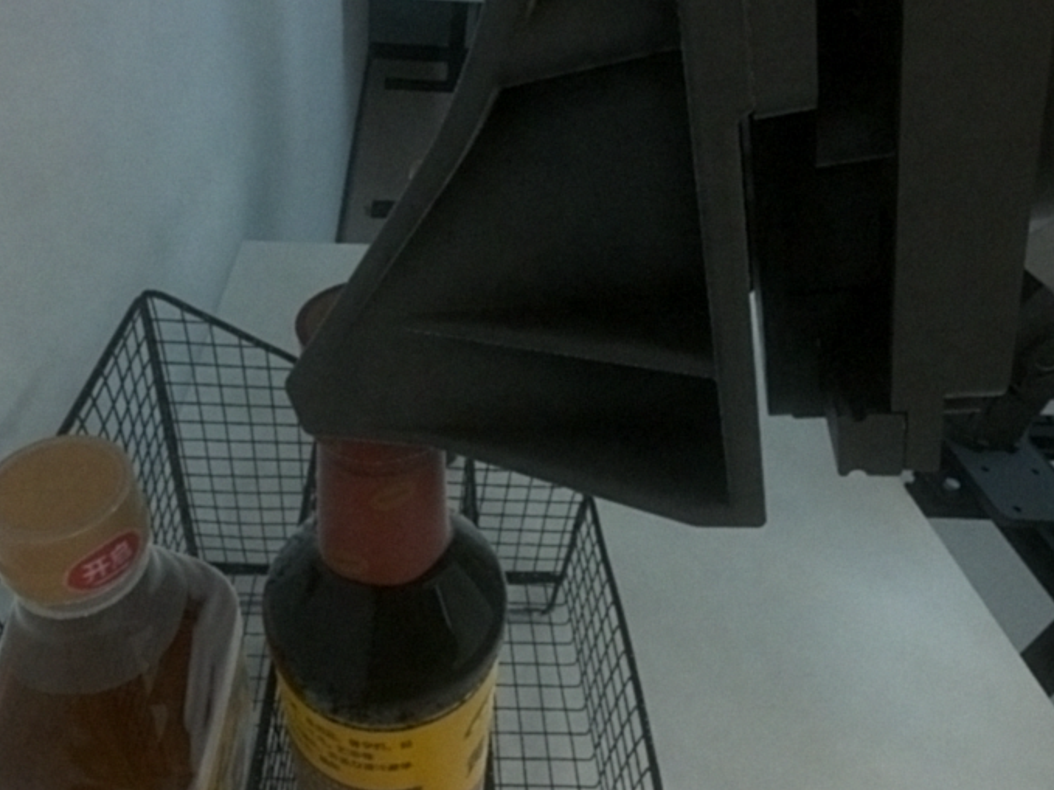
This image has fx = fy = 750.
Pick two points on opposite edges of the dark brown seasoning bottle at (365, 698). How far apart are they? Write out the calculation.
Actual span ≈ 5.4 cm
Edge pixels: (281, 694), (492, 705)
Span in pixels = √((492 − 281)² + (705 − 694)²) = 211 px
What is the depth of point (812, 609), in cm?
51.0
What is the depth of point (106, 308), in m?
0.456
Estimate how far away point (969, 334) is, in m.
0.075
